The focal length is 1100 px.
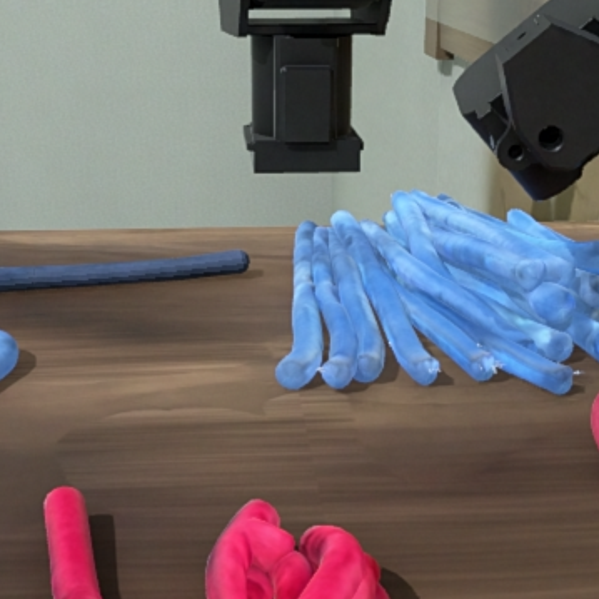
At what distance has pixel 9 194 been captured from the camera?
213.8cm

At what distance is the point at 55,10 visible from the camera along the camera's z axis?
203.7 centimetres

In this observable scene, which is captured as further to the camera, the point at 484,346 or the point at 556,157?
the point at 484,346

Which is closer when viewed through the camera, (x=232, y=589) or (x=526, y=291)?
(x=232, y=589)

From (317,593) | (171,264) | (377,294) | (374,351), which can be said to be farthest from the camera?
(171,264)

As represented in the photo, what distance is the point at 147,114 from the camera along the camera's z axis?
83.09 inches

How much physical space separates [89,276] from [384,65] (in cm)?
115.4

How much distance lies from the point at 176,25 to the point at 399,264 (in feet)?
5.790

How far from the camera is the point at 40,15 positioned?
6.687 ft

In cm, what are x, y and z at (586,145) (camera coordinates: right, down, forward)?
(6.7, -3.6, 25.6)

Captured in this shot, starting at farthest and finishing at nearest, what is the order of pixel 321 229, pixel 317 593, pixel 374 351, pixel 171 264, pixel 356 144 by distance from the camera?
pixel 356 144 > pixel 321 229 > pixel 171 264 > pixel 374 351 > pixel 317 593

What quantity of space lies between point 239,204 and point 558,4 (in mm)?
1897

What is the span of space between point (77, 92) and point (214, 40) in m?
0.276

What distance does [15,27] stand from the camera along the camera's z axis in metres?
2.041

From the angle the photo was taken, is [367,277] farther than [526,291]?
Yes

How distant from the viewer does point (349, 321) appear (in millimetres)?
345

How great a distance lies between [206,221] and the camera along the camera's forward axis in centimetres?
218.6

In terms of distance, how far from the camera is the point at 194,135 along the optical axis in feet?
6.991

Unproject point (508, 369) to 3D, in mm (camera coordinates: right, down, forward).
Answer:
(61, 21, 322)

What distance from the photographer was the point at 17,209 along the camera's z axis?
7.049ft

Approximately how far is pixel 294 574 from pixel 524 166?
12.0 cm

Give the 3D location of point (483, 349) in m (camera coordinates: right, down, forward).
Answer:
(0.055, 0.015, 0.330)

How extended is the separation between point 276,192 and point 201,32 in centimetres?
34.0
